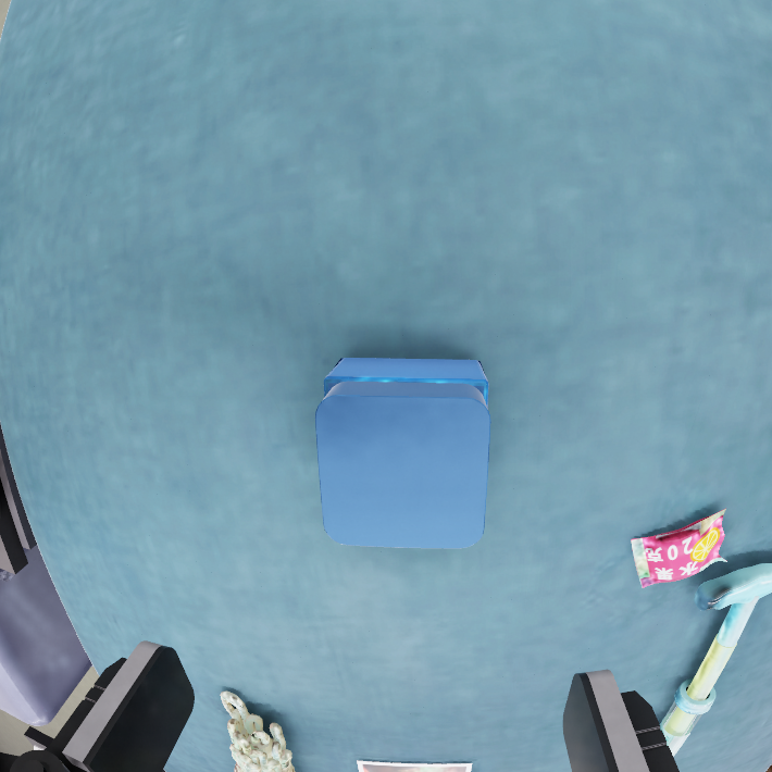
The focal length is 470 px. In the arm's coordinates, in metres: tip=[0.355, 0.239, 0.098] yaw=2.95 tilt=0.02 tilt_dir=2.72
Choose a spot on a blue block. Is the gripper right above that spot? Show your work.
Blue block: pixel (415, 477)
Spot straight below the gripper: (393, 508)
Offset right in the image ≈ 0.009 m
Offset up in the image ≈ 0.013 m
Image right, in the arm's axes = (cos(yaw), sin(yaw)) = (cos(2.95), sin(2.95)) = (-0.982, 0.190)
Image up, in the arm's axes = (-sin(yaw), cos(yaw)) = (-0.190, -0.982)
Move = offset right · image right + offset up · image up = 0.009 · (-0.982, 0.190) + 0.013 · (-0.190, -0.982) = (-0.011, -0.011) m
Target = tip + move = (0.355, 0.239) + (-0.011, -0.011) = (0.344, 0.228) m
Distance to move = √((-0.011)² + (-0.011)²) = 0.016 m
Lined up (within 0.02 m)? 0.016 < 0.02, so yes
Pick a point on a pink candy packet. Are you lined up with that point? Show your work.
Pink candy packet: pixel (676, 564)
Spot straight below the gripper: (393, 508)
Offset right in the image ≈ 0.149 m
Offset up in the image ≈ -0.072 m
Image right, in the arm's axes = (cos(yaw), sin(yaw)) = (cos(2.95), sin(2.95)) = (-0.982, 0.190)
Image up, in the arm's axes = (-sin(yaw), cos(yaw)) = (-0.190, -0.982)
Move = offset right · image right + offset up · image up = 0.149 · (-0.982, 0.190) + (-0.072) · (-0.190, -0.982) = (-0.133, 0.099) m
Target = tip + move = (0.355, 0.239) + (-0.133, 0.099) = (0.222, 0.338) m
Distance to move = √((-0.133)² + 0.099²) = 0.166 m
Lined up (within 0.02 m)? 0.166 ≥ 0.02, so no
